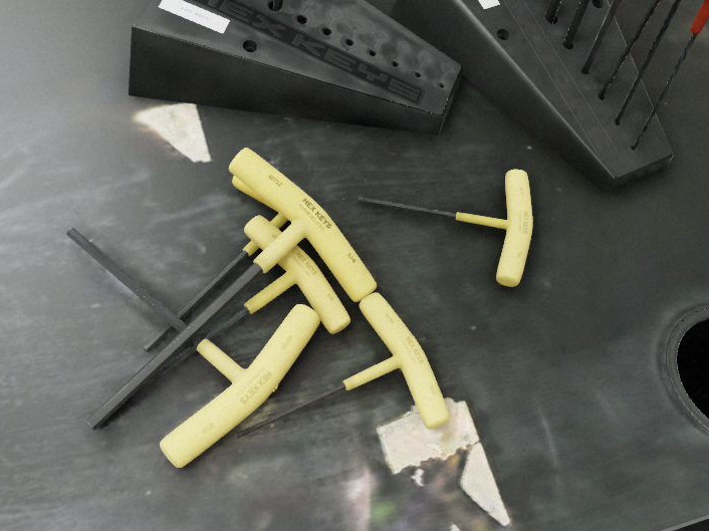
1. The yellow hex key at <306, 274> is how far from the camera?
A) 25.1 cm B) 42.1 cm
B
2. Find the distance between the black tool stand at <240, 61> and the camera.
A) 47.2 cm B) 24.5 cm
A
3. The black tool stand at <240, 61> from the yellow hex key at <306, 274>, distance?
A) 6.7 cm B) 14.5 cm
B
